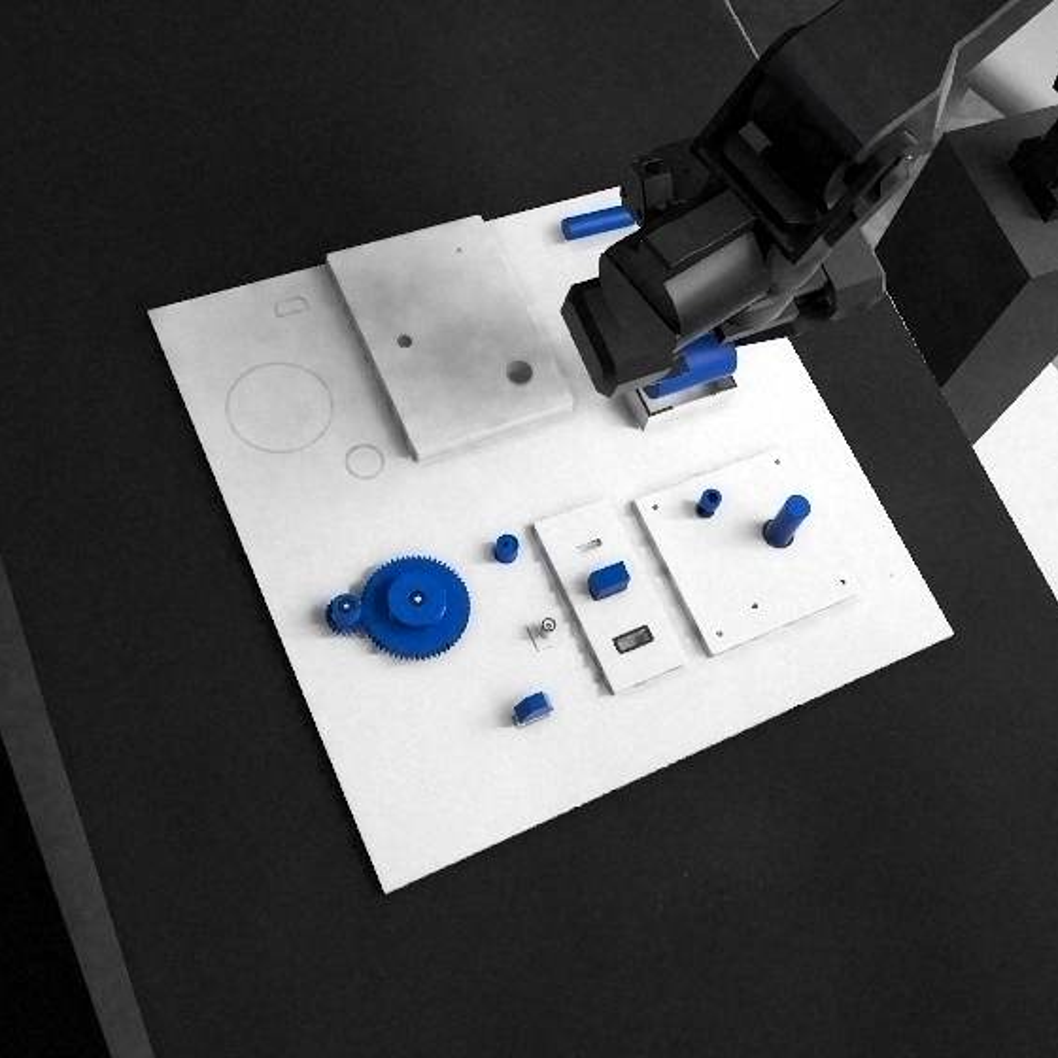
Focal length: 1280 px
How broad is the blue disc located at [405, 620]? Tell me briefly.
Around 2.3 in across.
Give me the range from the camera to the blue disc located at [405, 620]. Tell me briefly.
About 28.4 in from the camera.
